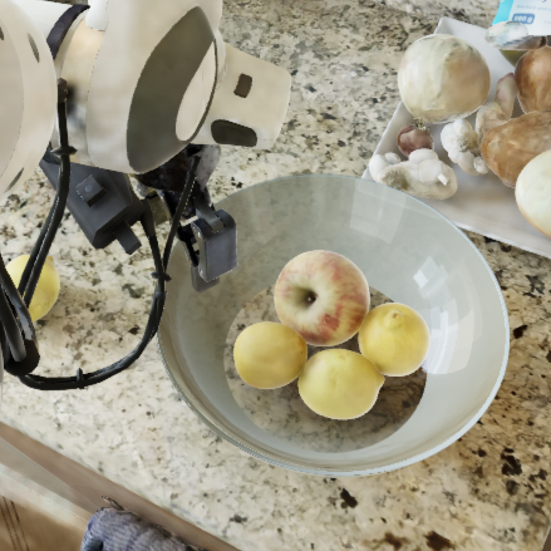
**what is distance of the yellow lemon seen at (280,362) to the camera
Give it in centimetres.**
101.5 cm

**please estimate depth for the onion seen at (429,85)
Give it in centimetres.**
119.2 cm

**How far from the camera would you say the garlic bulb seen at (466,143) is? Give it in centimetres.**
118.7 cm

